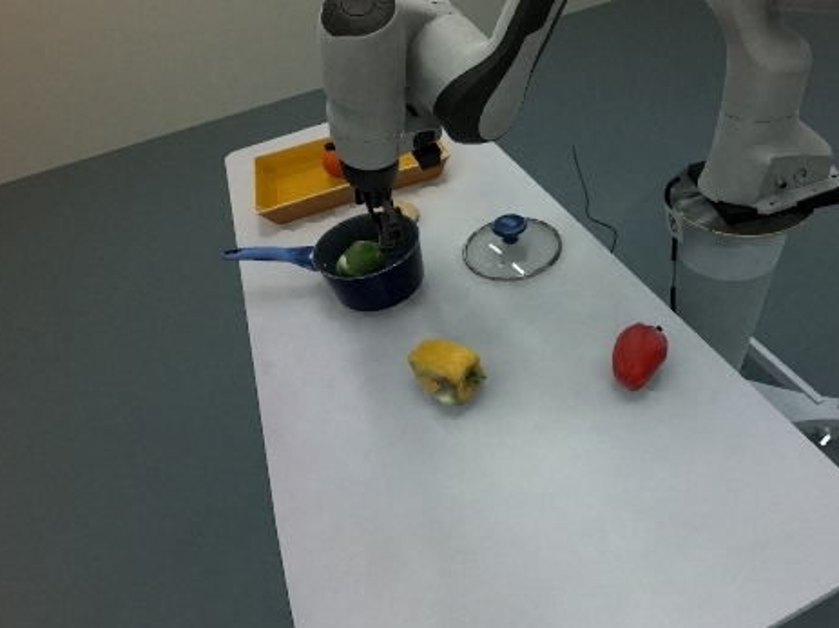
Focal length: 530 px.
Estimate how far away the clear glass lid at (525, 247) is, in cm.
91.8
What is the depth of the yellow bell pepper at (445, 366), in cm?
71.4
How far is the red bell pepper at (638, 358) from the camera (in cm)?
67.2
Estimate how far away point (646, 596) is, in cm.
51.0
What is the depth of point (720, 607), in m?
0.494
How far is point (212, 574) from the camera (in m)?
1.368
